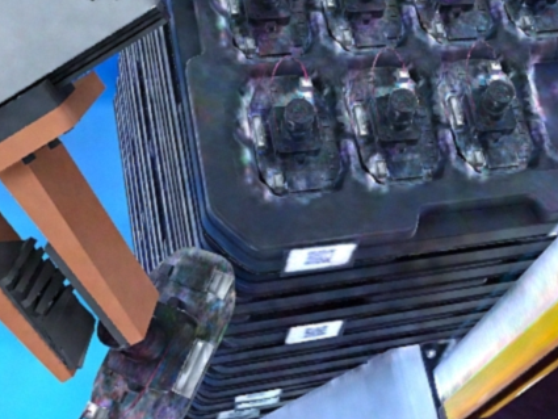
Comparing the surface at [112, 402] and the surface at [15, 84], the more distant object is the surface at [112, 402].
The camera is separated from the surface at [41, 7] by 21 cm.
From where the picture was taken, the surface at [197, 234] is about 45 cm away.
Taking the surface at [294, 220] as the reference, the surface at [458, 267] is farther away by 7 cm.
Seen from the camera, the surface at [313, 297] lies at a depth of 48 cm.
